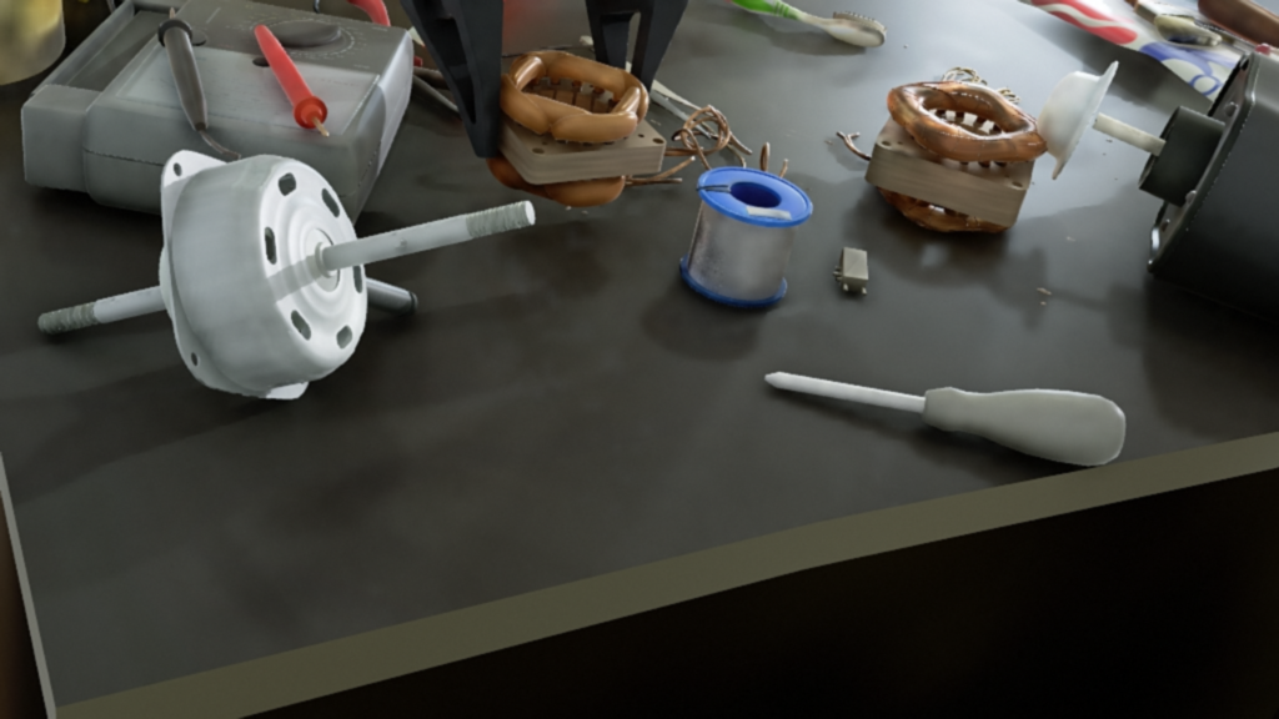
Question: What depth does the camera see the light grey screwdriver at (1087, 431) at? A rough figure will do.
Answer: About 21 in from the camera.

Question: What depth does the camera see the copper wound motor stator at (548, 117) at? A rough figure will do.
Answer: About 23 in from the camera.

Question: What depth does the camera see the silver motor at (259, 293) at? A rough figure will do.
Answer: About 17 in from the camera.

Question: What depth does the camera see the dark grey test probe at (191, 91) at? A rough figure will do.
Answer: About 21 in from the camera.

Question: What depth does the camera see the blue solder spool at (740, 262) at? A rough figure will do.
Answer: About 23 in from the camera.

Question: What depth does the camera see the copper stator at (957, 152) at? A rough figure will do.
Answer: About 26 in from the camera.

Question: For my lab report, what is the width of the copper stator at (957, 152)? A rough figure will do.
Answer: Probably around 3 in.

